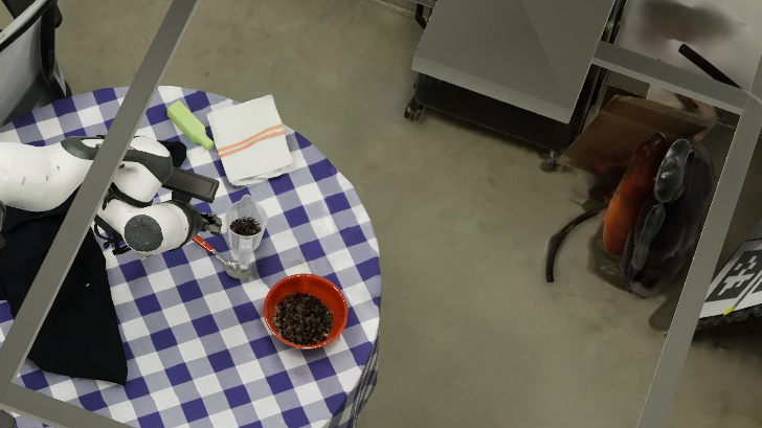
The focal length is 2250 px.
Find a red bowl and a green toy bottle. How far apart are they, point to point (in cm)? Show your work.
Red bowl: at (336, 299), depth ≈ 441.6 cm
Green toy bottle: at (175, 114), depth ≈ 457.6 cm
Offset in the image plane ≈ 50.3 cm
Depth offset = 457.6 − 441.6 = 16.0 cm
Straight-line distance = √(offset in the image plane² + depth offset²) = √(50.3² + 16.0²) = 52.8 cm
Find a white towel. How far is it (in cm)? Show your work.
Position in the image: (250, 150)
Edges: (217, 152), (284, 132)
Apparent span = √((284 − 217)² + (152 − 132)²) = 70 px
Physical span ≈ 14.1 cm
Depth = focal length × physical span / apparent span = 2250 × 14.1 / 70 = 453.2 cm
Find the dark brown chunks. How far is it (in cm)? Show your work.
Position in the image: (307, 333)
Edges: (273, 318), (332, 318)
Apparent span = 332 − 273 = 59 px
Physical span ≈ 11.7 cm
Depth = focal length × physical span / apparent span = 2250 × 11.7 / 59 = 446.2 cm
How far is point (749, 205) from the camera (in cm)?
552.0
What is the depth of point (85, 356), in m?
4.334
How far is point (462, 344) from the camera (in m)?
5.271
